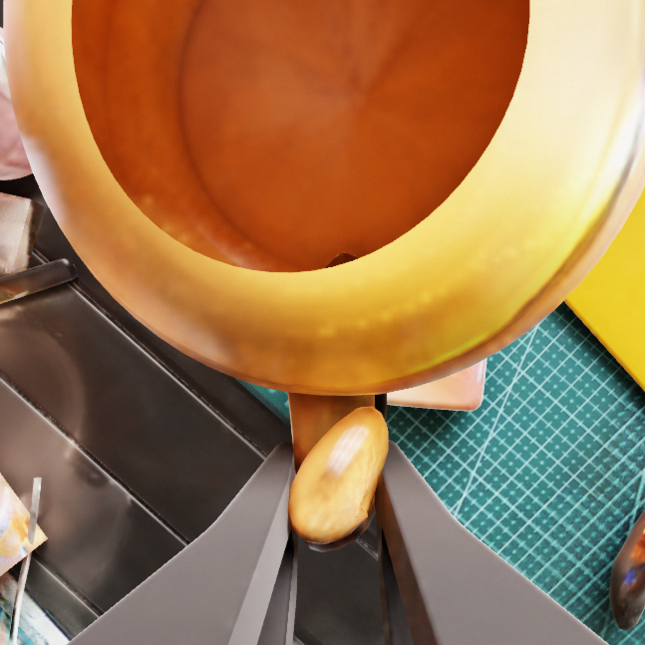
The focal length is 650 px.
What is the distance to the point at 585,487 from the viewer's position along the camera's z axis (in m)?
0.286

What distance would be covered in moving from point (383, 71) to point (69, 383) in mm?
235

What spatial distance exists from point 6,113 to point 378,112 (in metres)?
0.175

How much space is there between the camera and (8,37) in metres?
0.087

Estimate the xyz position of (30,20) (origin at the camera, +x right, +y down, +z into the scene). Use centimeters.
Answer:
(-3.6, -3.7, 7.9)

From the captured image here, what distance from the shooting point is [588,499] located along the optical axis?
28.6 cm

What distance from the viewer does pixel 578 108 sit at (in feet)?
0.238

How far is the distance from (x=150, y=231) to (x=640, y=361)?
0.801ft

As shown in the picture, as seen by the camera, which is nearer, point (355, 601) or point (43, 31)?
point (43, 31)

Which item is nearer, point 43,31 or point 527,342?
point 43,31

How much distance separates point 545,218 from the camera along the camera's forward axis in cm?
7.7

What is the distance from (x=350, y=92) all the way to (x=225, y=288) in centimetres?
7.9

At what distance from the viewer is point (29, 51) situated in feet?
0.265

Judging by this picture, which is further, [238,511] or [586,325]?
[586,325]

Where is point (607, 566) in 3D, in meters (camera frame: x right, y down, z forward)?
(0.127, 0.109, 0.289)

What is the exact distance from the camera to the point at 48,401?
31.6 cm

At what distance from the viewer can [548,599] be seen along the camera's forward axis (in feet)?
0.206
